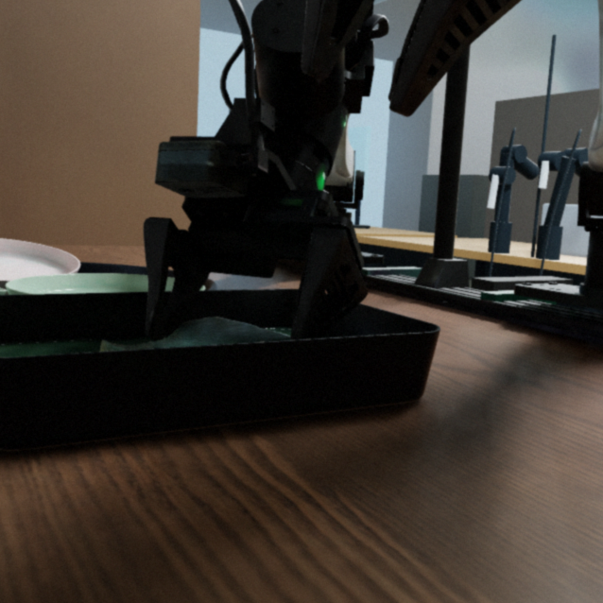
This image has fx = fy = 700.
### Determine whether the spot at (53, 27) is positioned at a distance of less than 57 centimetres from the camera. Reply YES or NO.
NO.

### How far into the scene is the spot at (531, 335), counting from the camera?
About 66.0 centimetres.

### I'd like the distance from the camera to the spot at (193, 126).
About 146.8 centimetres.

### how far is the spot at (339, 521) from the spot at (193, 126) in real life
About 131.1 centimetres.

